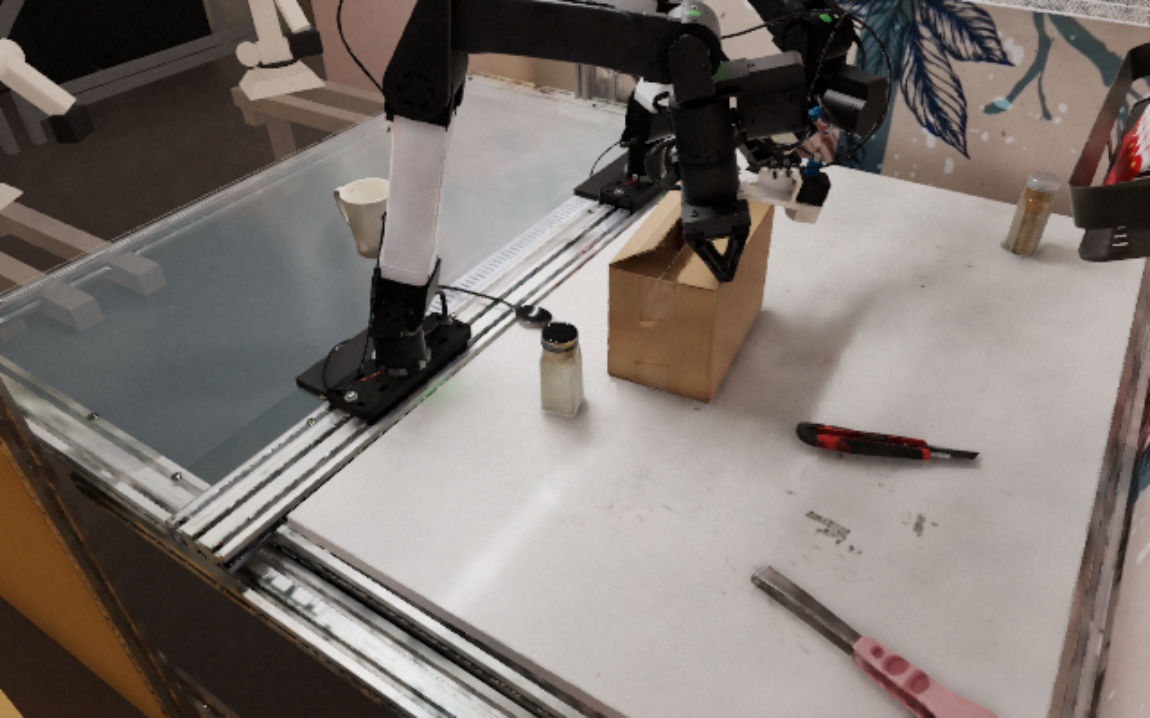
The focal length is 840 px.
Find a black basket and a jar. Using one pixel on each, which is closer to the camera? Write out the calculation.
Black basket: pixel (1086, 203), depth ≈ 60.8 cm
Jar: pixel (1028, 212), depth ≈ 120.0 cm
Depths: 60.8 < 120.0
Closer to the camera: black basket
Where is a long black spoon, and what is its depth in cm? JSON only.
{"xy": [534, 311], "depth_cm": 114.8}
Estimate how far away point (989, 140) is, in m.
1.402
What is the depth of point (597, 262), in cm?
125.5
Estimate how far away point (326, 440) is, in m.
0.961
